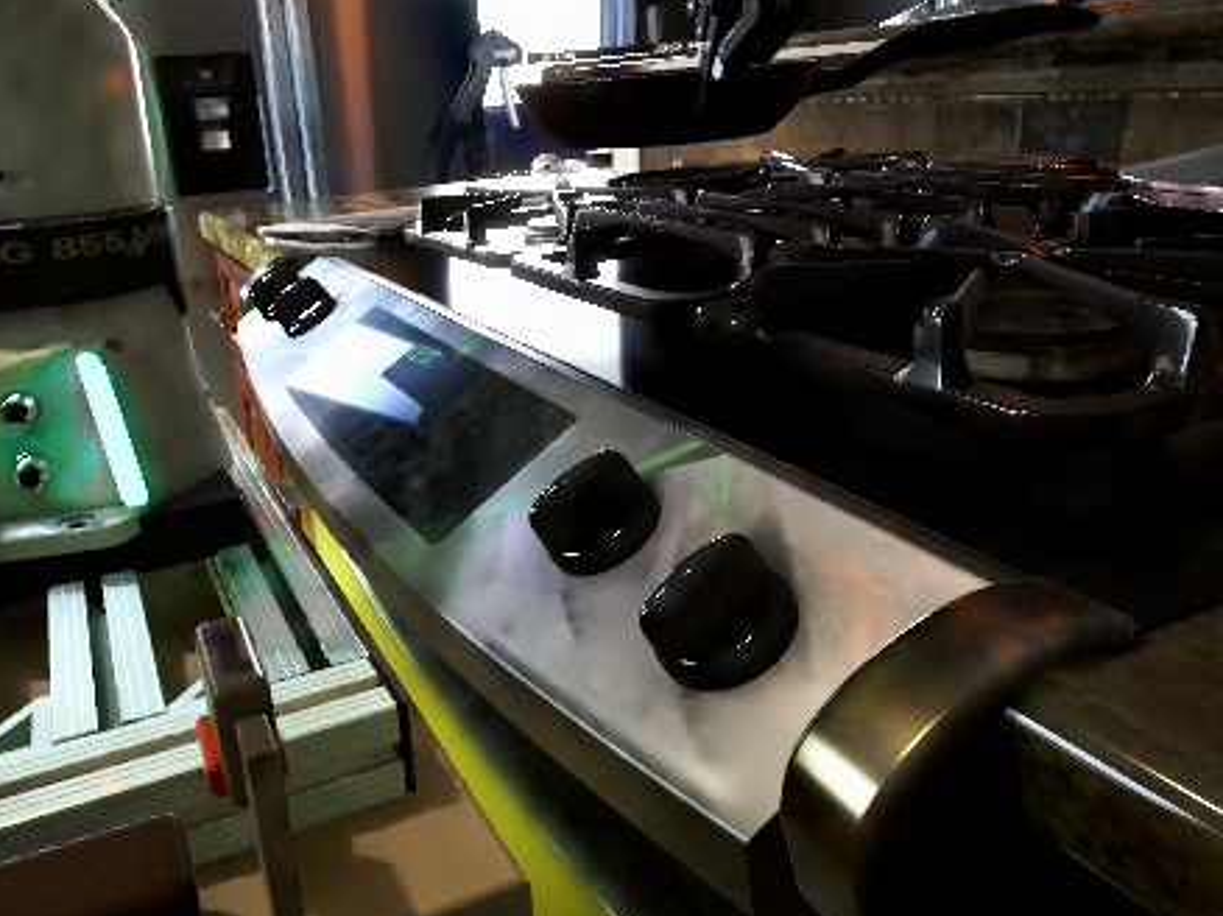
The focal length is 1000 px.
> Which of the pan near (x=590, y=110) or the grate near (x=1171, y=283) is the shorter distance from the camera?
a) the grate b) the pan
a
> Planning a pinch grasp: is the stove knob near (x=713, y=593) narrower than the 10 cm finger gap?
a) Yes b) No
a
